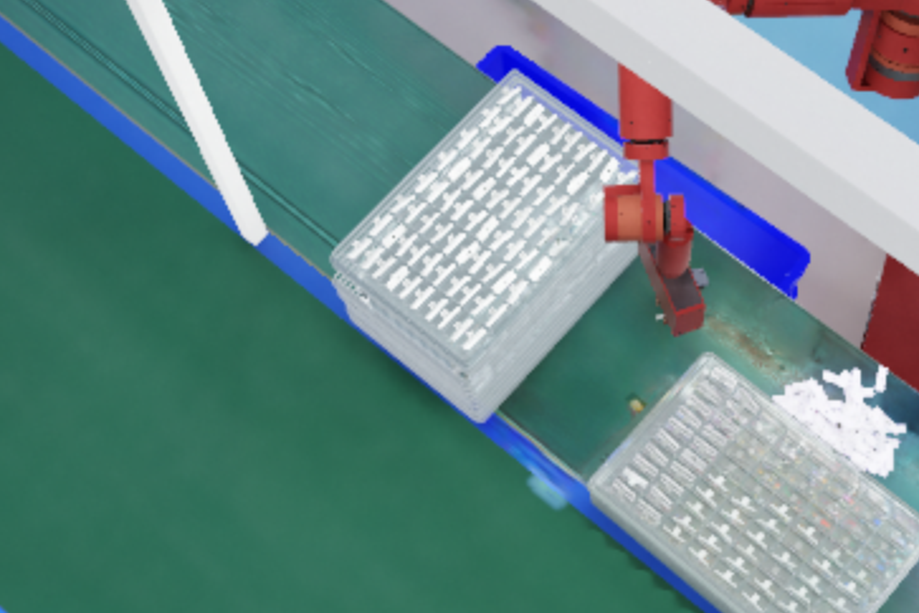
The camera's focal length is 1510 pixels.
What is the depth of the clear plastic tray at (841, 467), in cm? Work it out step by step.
Real span: about 38.8 cm
Edges: (645, 416), (880, 604)
Span in the image = sqrt((880 - 645)^2 + (604 - 416)^2) = 301 px
Distance = focal length * real span / span in the image = 1510 * 38.8 / 301 = 194.6 cm
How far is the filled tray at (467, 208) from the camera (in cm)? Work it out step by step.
Real span: about 38.5 cm
Edges: (396, 316), (580, 116)
Span in the image = sqrt((580 - 396)^2 + (316 - 116)^2) = 272 px
Distance = focal length * real span / span in the image = 1510 * 38.5 / 272 = 213.7 cm
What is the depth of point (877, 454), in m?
2.097
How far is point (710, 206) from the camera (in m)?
2.751
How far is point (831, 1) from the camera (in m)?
1.784
